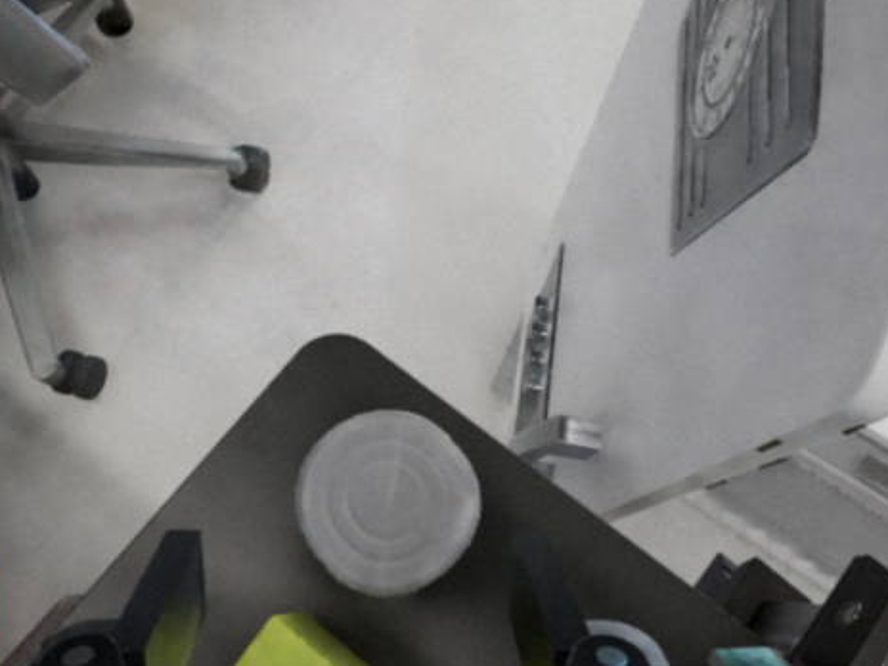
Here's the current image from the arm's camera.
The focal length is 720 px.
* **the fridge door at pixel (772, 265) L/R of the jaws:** right
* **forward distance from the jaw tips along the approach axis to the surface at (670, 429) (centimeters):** 6
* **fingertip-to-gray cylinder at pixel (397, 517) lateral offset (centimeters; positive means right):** +1
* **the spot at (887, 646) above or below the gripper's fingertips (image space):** below
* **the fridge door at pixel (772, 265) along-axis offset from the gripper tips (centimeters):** 2
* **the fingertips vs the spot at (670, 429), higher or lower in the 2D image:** lower
